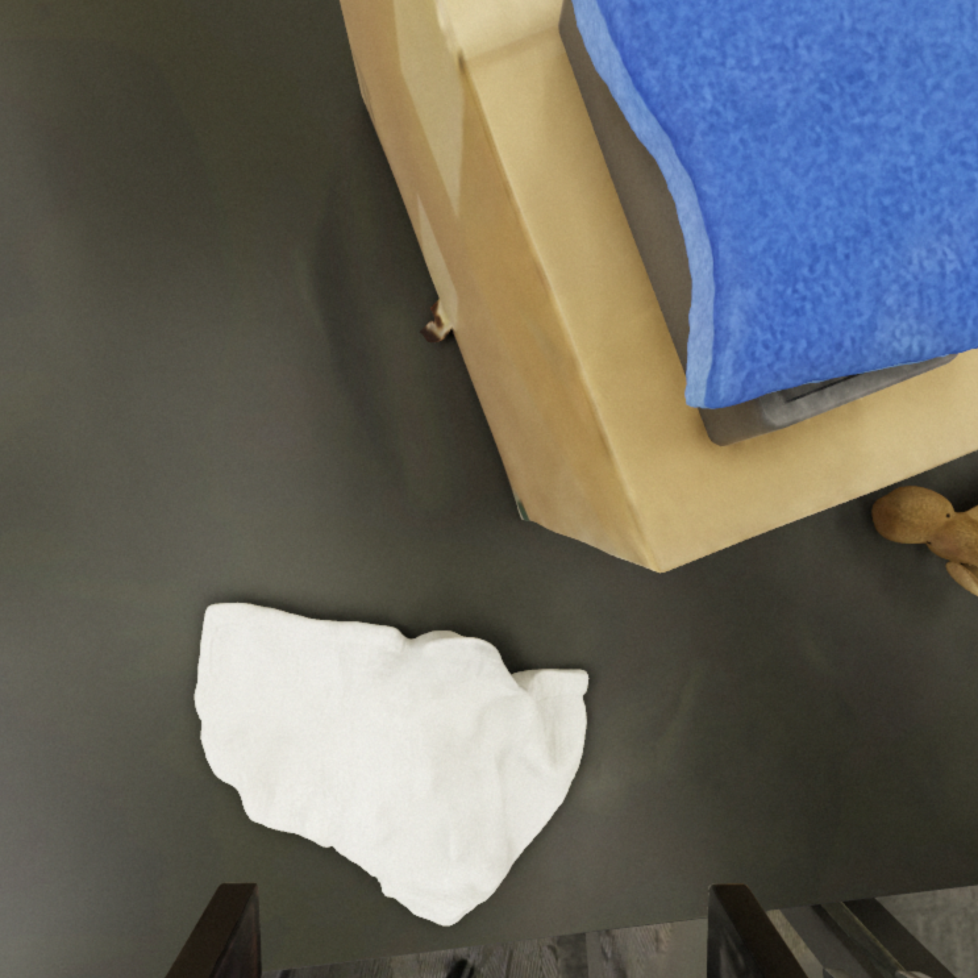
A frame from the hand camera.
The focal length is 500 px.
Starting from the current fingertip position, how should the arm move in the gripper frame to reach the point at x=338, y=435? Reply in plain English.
4.1 in left, 4.4 in up and 11.9 in forward from the fingertips.

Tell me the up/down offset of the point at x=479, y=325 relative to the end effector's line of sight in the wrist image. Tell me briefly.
Looks like 6.4 in up.

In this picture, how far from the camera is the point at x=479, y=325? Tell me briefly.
The point at x=479, y=325 sits about 10.5 in away.

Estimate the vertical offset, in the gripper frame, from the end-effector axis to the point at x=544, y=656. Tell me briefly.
Move 2.7 in down.

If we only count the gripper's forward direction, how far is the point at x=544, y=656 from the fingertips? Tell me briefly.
Estimated 11.6 in.

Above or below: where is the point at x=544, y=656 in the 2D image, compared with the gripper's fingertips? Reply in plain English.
In the 2D image, the point at x=544, y=656 is above the gripper's fingertips.

